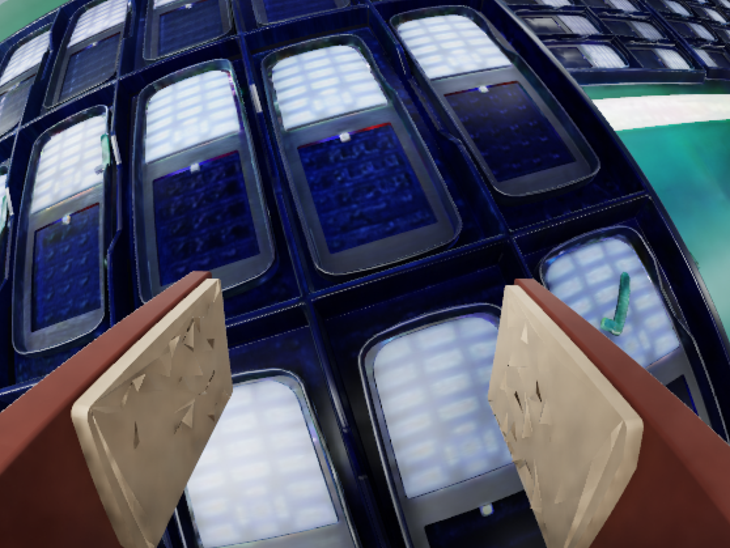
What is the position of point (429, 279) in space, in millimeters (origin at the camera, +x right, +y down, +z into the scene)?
(20, 2, 132)

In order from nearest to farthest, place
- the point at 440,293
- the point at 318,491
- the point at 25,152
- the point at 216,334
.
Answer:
the point at 216,334, the point at 318,491, the point at 440,293, the point at 25,152

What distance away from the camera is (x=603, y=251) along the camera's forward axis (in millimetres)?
134

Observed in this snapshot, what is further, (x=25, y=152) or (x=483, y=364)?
(x=25, y=152)

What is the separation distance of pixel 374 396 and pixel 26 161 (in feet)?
0.685

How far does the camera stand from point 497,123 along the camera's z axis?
0.162m

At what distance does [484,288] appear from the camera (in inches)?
5.29

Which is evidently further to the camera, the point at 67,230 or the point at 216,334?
the point at 67,230

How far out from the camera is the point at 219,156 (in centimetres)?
15.8

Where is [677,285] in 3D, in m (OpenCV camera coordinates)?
(0.117, 0.004, 0.128)

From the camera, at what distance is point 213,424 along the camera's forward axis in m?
0.061

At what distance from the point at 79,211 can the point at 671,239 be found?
0.783 feet

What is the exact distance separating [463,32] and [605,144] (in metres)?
0.091

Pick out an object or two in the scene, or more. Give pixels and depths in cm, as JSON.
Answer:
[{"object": "handset", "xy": [26, 59], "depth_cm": 20.3}]

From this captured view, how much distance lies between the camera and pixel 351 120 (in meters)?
0.162

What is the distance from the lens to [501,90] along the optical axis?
170mm

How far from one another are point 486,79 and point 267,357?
14.8 centimetres

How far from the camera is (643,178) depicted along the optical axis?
0.135 metres
